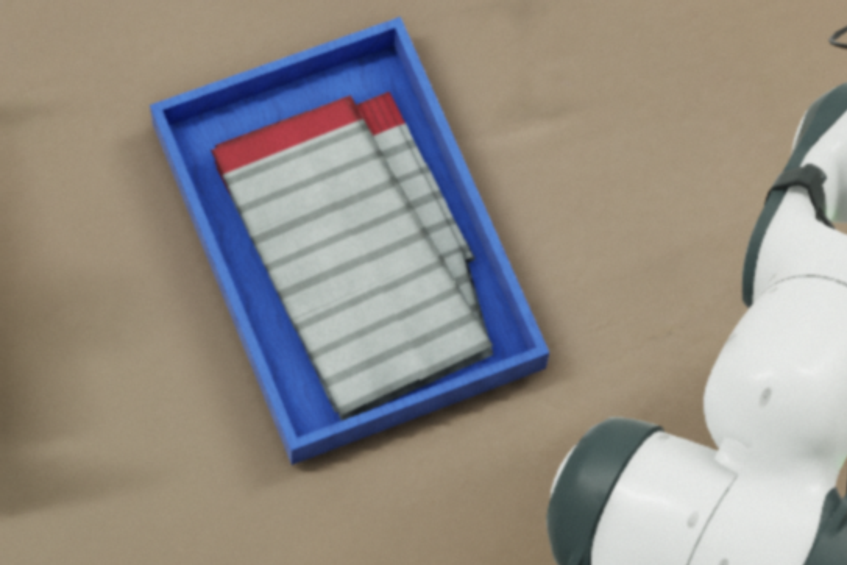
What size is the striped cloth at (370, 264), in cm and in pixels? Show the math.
Physical size ≈ 25.5 cm
Opposite edges: (297, 114), (428, 383)
Size in pixels = √((428 − 297)² + (383 − 114)²) = 299 px
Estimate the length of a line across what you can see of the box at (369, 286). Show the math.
Physical size ≈ 32.8 cm
Opposite edges: (277, 59), (422, 414)
Size in pixels = √((422 − 277)² + (414 − 59)²) = 383 px
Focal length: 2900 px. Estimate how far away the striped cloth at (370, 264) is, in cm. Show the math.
Depth = focal length × physical size ÷ size in pixels = 2900 × 25.5 ÷ 299 = 247.3 cm
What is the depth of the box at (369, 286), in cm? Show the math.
Depth = focal length × physical size ÷ size in pixels = 2900 × 32.8 ÷ 383 = 248.4 cm
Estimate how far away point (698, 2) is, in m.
2.476
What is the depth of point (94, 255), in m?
2.368
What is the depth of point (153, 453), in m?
2.313
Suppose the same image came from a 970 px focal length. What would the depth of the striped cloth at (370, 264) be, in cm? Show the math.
Depth = focal length × physical size ÷ size in pixels = 970 × 25.5 ÷ 299 = 82.7 cm
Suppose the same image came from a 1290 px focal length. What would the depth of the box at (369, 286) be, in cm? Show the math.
Depth = focal length × physical size ÷ size in pixels = 1290 × 32.8 ÷ 383 = 110.5 cm
